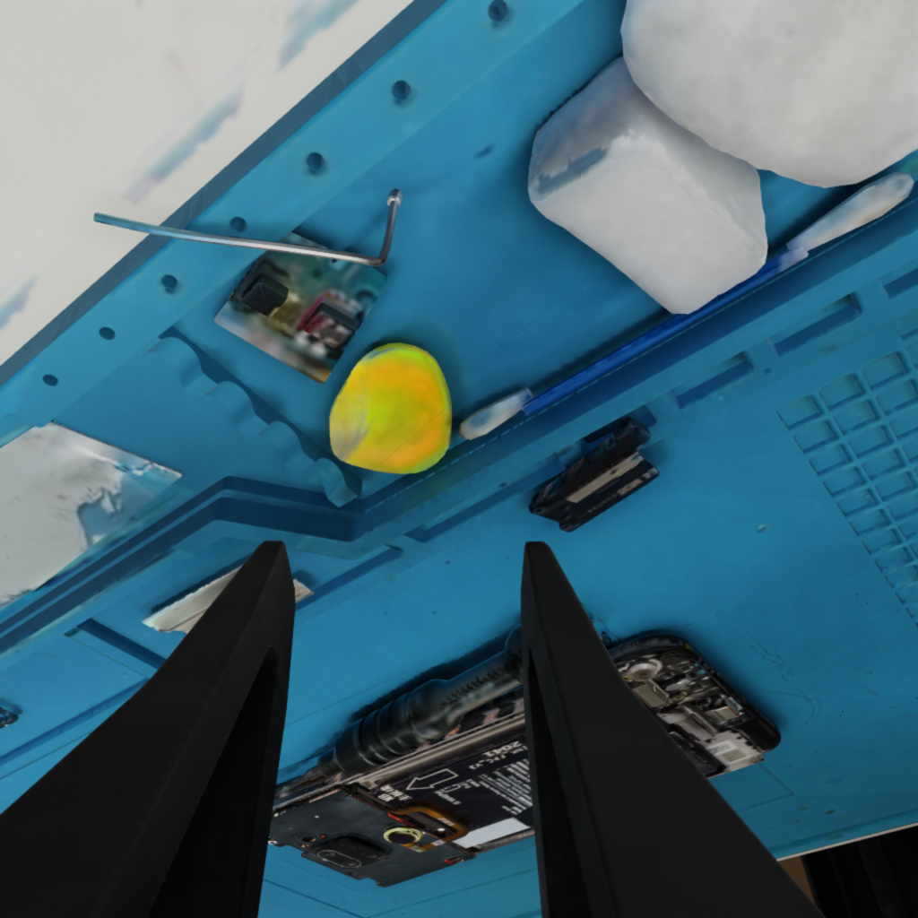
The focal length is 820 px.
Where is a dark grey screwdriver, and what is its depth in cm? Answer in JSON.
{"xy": [441, 717], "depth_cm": 20.4}
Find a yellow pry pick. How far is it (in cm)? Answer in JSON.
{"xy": [397, 394], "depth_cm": 14.5}
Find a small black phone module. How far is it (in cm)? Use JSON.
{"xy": [619, 466], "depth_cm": 15.3}
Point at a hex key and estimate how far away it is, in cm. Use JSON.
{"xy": [395, 194], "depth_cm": 12.1}
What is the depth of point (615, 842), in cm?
7.0
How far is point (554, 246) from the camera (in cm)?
12.9
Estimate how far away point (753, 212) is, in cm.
11.1
